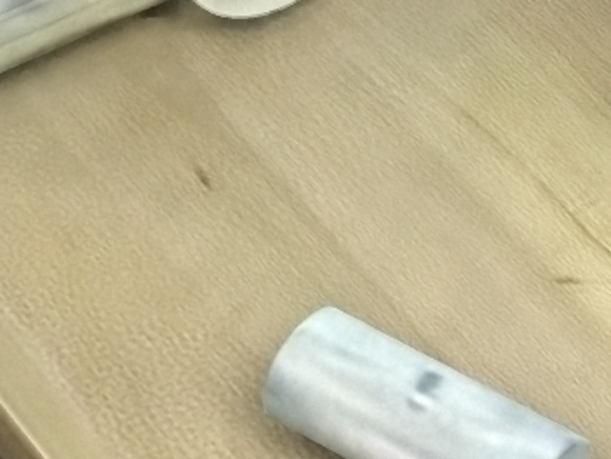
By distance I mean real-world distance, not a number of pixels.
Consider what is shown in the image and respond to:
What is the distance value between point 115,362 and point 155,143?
0.080 meters

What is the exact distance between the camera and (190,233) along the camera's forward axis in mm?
1115

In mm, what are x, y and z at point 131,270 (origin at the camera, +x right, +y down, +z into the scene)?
(-48, 11, 1107)

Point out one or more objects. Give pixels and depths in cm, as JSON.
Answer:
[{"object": "pale cylinder", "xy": [352, 372], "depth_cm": 103.9}]

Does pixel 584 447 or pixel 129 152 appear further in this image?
pixel 129 152

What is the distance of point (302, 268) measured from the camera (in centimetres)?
110.6

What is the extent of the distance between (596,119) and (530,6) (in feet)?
0.157

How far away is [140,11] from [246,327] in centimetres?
12.0

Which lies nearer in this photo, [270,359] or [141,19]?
[270,359]

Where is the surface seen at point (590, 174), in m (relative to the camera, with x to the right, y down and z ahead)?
(0.080, -0.015, 1.127)

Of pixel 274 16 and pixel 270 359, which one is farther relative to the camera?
pixel 274 16

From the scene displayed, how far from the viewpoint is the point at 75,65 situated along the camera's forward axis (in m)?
1.158

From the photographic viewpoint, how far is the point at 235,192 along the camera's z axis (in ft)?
3.692

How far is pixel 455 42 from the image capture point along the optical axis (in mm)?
1161

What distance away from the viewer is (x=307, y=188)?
112.6 cm

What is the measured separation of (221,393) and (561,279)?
0.100m

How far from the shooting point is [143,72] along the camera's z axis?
115.6 cm

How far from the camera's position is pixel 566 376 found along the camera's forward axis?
1.080 metres
